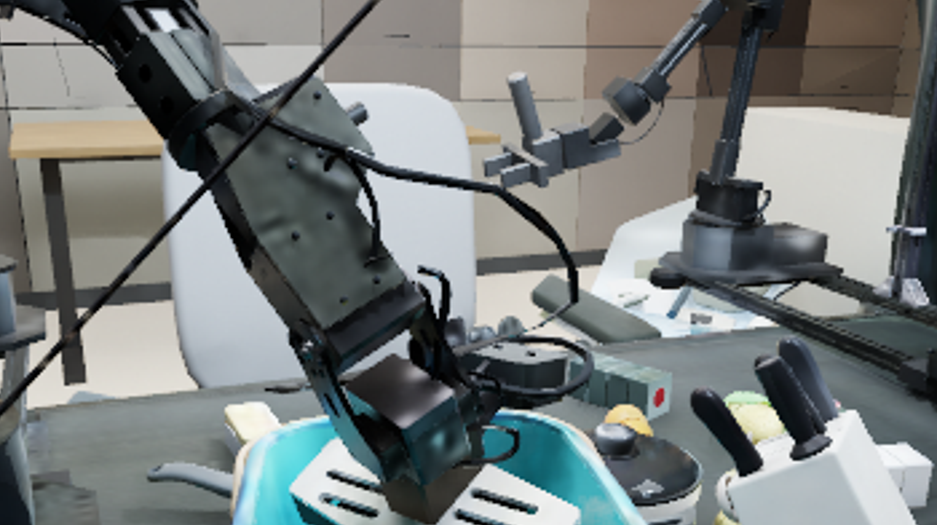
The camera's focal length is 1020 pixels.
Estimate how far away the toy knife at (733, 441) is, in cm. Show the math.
Physical size: about 5.6 cm
Endpoints: (696, 388), (756, 474)
Size in pixels = sqrt((756 - 696)^2 + (474 - 388)^2) = 105 px
Depth = focal length * physical size / size in pixels = 1020 * 5.6 / 105 = 54.4 cm
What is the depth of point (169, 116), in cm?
41.5
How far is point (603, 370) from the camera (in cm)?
94.2
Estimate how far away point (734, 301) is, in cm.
130.3
